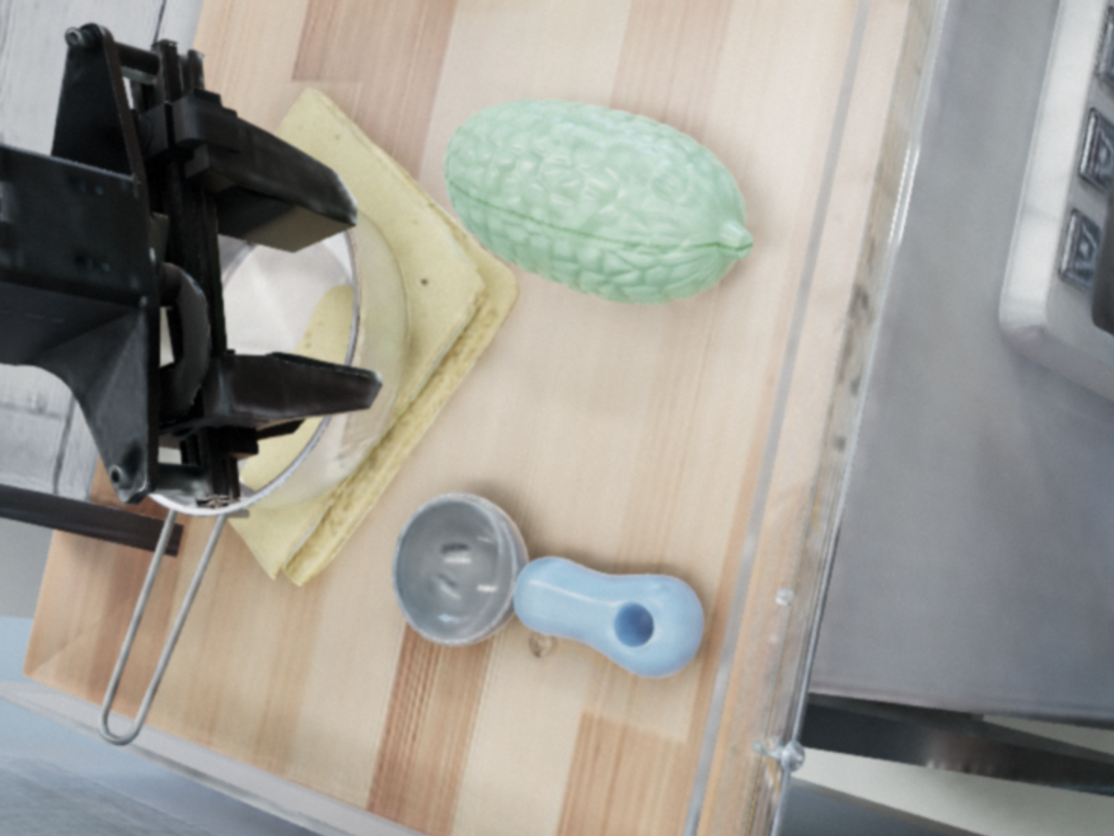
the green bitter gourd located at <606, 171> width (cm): 4
